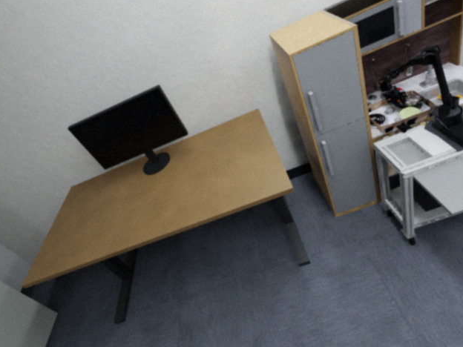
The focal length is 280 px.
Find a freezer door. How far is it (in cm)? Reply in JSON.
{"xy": [331, 72], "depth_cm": 124.5}
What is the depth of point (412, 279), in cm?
140.6
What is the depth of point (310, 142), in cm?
158.9
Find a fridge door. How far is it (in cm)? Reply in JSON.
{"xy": [355, 168], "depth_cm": 159.4}
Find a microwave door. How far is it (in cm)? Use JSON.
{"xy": [389, 24], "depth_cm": 127.3}
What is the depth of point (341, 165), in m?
1.571
